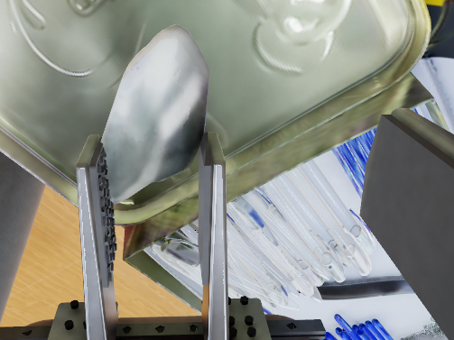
Need to align with the pen barrel located at (326, 194): what's my horizontal and vertical correction, in inches? Answer: 3.8 inches right, 3.9 inches down.
Need to align with the spot at (165, 329): what's my horizontal and vertical correction, in inches? Answer: 0.2 inches left, 4.4 inches down.
Need to align with the spot at (122, 327): what's my horizontal and vertical correction, in inches? Answer: 1.0 inches left, 4.4 inches down.
In the direction the fingers point, how far is the pen barrel located at (326, 194) ahead of the jaws, in inches? Answer: 6.3 inches.
How much more must the gripper move forward for its fingers to be level with the spot at (122, 327), in inches? Answer: 2.4 inches.
Along the direction of approach, how far does the spot at (165, 329) lie ahead of the tips, in inches? Answer: 2.3 inches.
